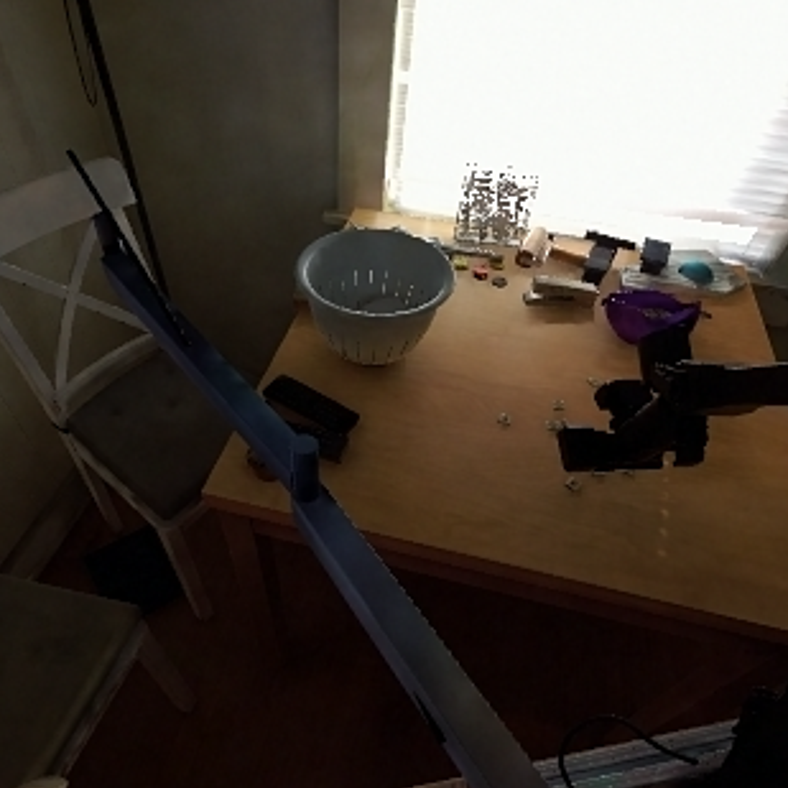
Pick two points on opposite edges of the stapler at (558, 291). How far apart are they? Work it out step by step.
Physical size ≈ 12.9 cm
Edges: (533, 290), (598, 294)
Apparent size = √((598 − 533)² + (294 − 290)²) = 65 px
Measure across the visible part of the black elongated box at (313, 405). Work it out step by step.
Physical size ≈ 16.0 cm
Edges: (270, 384), (354, 426)
Apparent size = √((354 − 270)² + (426 − 384)²) = 94 px
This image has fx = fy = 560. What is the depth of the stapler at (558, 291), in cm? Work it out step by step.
Distance = focal length × physical size ÷ apparent size = 560 × 12.9 ÷ 65 = 111.1 cm
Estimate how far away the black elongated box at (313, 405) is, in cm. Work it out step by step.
Distance = focal length × physical size ÷ apparent size = 560 × 16.0 ÷ 94 = 95.3 cm
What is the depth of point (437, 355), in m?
1.03
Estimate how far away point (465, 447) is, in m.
0.89
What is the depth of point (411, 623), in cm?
26.0
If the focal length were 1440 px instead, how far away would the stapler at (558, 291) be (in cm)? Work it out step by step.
Distance = focal length × physical size ÷ apparent size = 1440 × 12.9 ÷ 65 = 285.8 cm
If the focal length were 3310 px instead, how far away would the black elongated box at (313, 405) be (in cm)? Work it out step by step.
Distance = focal length × physical size ÷ apparent size = 3310 × 16.0 ÷ 94 = 563.4 cm
